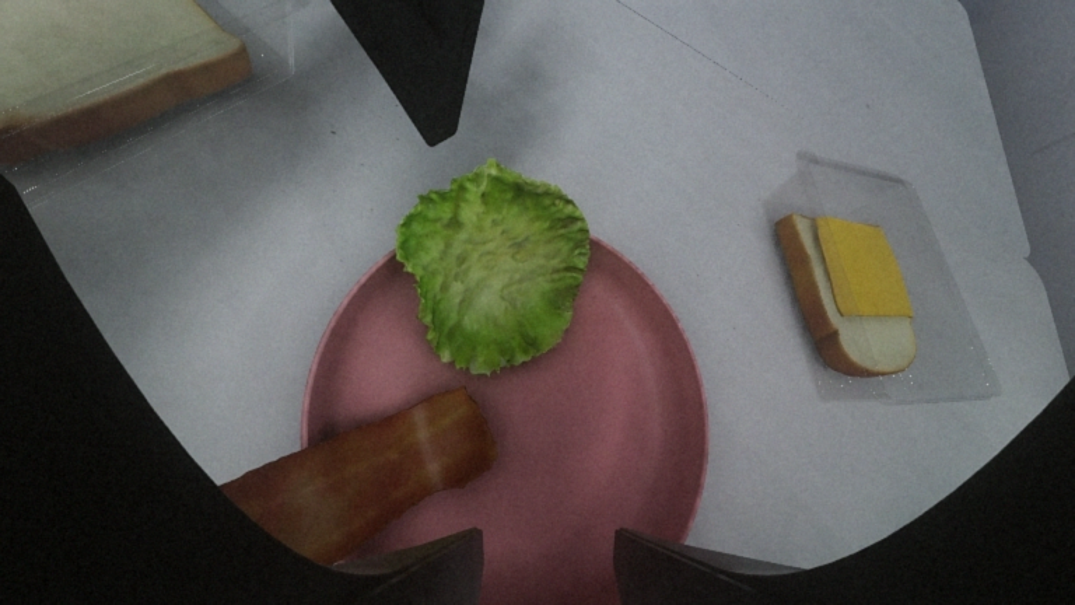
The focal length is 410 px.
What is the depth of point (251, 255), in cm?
21.3
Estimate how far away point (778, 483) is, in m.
0.275
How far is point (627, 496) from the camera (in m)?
0.232
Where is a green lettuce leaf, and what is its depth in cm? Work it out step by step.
Pixel: (485, 313)
Edge pixels: (453, 176), (541, 352)
Size in pixels = √((541 − 453)² + (352 − 176)²) = 197 px
Physical size ≈ 10.4 cm
Depth = focal length × physical size ÷ size in pixels = 410 × 10.4 ÷ 197 = 21.6 cm
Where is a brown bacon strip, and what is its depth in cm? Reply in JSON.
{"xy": [325, 521], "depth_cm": 15.2}
